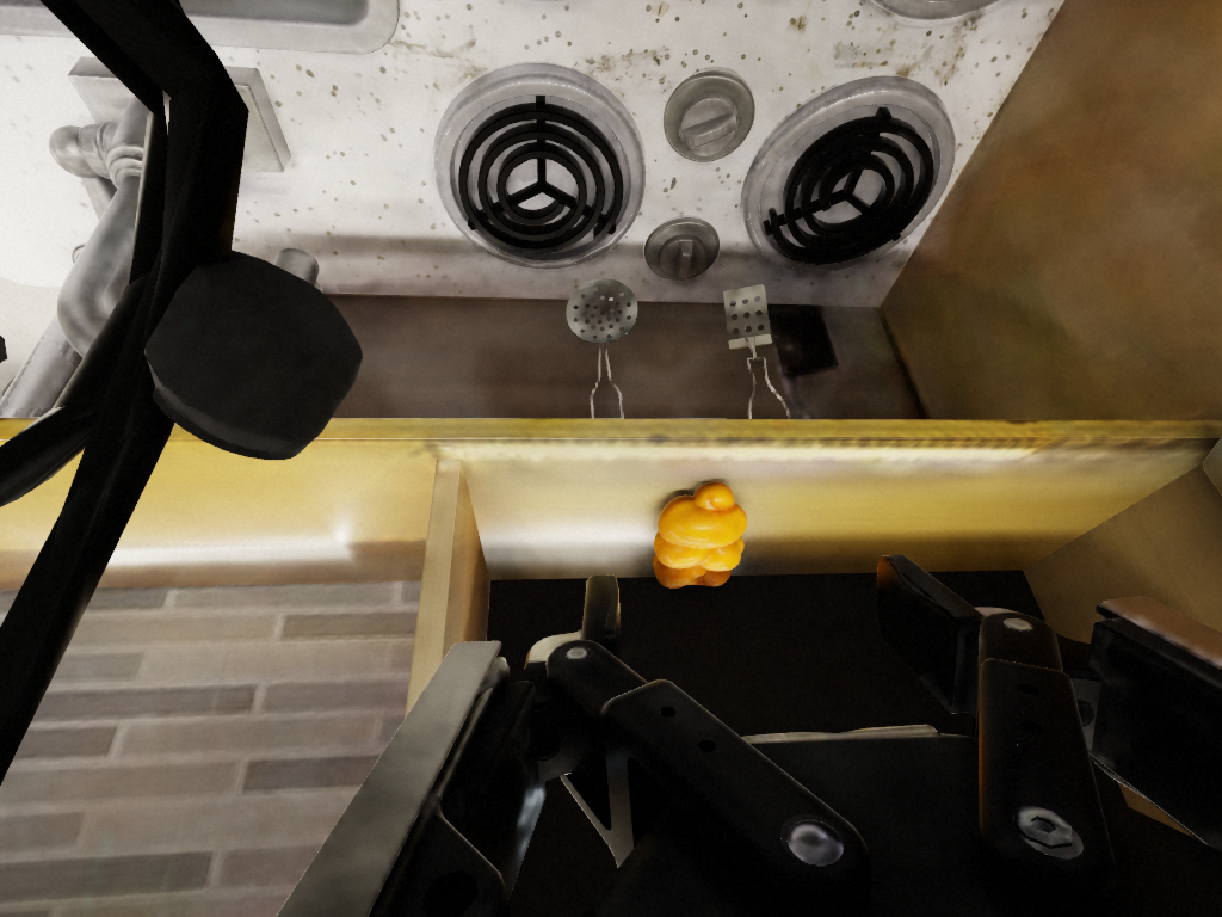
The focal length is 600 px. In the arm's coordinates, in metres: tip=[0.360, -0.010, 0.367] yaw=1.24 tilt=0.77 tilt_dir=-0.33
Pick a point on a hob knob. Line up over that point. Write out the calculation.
Hob knob: at (689, 259)
Where the gripper would land: (650, 59)
Gap right in the image ≈ 0.025 m
Gap up in the image ≈ -0.122 m
Image right, in the arm's axes = (cos(yaw), sin(yaw)) = (cos(1.24), sin(1.24)) = (0.325, 0.946)
Image up, in the arm's axes = (-sin(yaw), cos(yaw)) = (-0.946, 0.325)
Move = gap right × image right + gap up × image up = 0.025 × (0.325, 0.946) + (-0.122) × (-0.946, 0.325) = (0.124, -0.016) m
Goal = tip + move = (0.360, -0.010) + (0.124, -0.016) = (0.484, -0.026) m
Distance to move = √(0.124² + (-0.016)²) = 0.125 m
Lined up already (within 0.02 m)? 0.125 ≥ 0.02, so no
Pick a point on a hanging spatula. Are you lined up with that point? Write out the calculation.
Hanging spatula: at (745, 293)
Where the gripper would land: (650, 59)
Gap right in the image ≈ 0.057 m
Gap up in the image ≈ -0.118 m
Image right, in the arm's axes = (cos(yaw), sin(yaw)) = (cos(1.24), sin(1.24)) = (0.325, 0.946)
Image up, in the arm's axes = (-sin(yaw), cos(yaw)) = (-0.946, 0.325)
Move = gap right × image right + gap up × image up = 0.057 × (0.325, 0.946) + (-0.118) × (-0.946, 0.325) = (0.130, 0.016) m
Goal = tip + move = (0.360, -0.010) + (0.130, 0.016) = (0.490, 0.006) m
Distance to move = √(0.130² + 0.016²) = 0.131 m
Lined up (within 0.02 m)? 0.131 ≥ 0.02, so no
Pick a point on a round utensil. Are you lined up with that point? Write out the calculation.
Round utensil: at (580, 318)
Where the gripper would land: (650, 59)
Gap right in the image ≈ -0.052 m
Gap up in the image ≈ -0.114 m
Image right, in the arm's axes = (cos(yaw), sin(yaw)) = (cos(1.24), sin(1.24)) = (0.325, 0.946)
Image up, in the arm's axes = (-sin(yaw), cos(yaw)) = (-0.946, 0.325)
Move = gap right × image right + gap up × image up = -0.052 × (0.325, 0.946) + (-0.114) × (-0.946, 0.325) = (0.091, -0.086) m
Goal = tip + move = (0.360, -0.010) + (0.091, -0.086) = (0.451, -0.096) m
Distance to move = √(0.091² + (-0.086)²) = 0.125 m
Lined up (within 0.02 m)? 0.125 ≥ 0.02, so no
